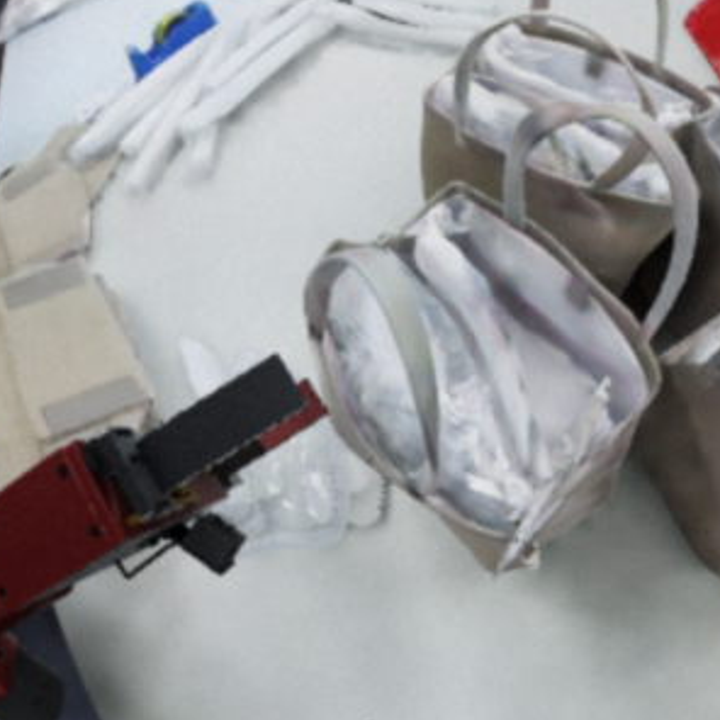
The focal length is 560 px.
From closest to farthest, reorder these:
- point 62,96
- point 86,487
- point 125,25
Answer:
1. point 86,487
2. point 62,96
3. point 125,25

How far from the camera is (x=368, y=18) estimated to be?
38.49 inches

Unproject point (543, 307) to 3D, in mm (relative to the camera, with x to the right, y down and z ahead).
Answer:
(163, -46, 478)

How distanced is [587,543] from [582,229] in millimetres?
368

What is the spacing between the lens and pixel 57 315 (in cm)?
71.6

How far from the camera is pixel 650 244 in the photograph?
1.489 ft

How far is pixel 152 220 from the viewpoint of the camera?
92.3cm

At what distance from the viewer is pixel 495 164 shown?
49.6cm

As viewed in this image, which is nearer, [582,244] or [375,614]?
[582,244]

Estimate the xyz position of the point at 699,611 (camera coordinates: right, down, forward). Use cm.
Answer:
(38.9, 31.6, 53.9)

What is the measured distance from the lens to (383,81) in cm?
95.3

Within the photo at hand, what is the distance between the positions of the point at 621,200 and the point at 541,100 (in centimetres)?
14.0

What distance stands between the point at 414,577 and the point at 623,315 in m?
0.398

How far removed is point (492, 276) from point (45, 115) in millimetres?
1223

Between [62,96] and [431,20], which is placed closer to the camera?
[431,20]

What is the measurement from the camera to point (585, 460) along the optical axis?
0.361 m

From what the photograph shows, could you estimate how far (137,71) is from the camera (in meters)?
1.050
